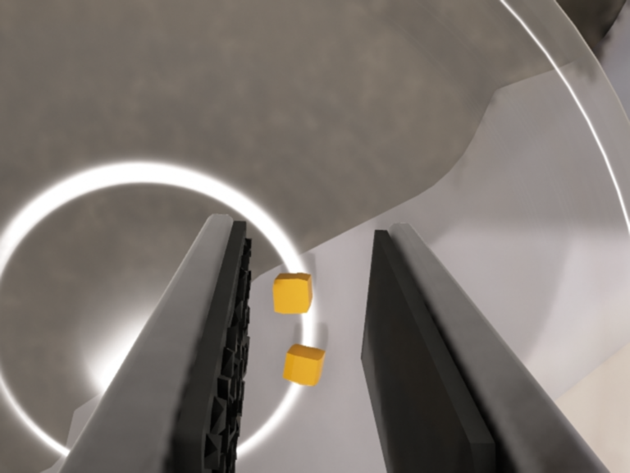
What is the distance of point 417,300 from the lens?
6.4cm

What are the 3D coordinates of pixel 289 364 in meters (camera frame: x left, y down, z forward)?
(0.005, 0.026, 0.112)

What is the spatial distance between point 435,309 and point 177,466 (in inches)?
1.29

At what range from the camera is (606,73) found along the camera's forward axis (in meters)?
0.118

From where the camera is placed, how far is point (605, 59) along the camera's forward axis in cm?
11.7

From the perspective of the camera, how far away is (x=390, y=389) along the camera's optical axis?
0.071 m

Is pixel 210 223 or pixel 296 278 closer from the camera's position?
pixel 210 223

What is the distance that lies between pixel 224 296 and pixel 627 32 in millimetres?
108

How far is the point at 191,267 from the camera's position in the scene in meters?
0.066

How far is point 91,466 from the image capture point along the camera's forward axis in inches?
1.40

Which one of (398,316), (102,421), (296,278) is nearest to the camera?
(102,421)

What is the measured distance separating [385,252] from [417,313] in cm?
1.8

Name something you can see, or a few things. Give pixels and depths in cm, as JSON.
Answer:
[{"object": "yellow brick", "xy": [299, 290], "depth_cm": 11.0}]

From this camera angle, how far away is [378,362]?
0.079m

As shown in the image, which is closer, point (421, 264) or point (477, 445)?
point (477, 445)

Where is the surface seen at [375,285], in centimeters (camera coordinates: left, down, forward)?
(-0.9, 0.8, 8.4)

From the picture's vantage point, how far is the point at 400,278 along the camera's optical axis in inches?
2.74

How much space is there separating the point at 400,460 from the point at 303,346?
0.183 ft
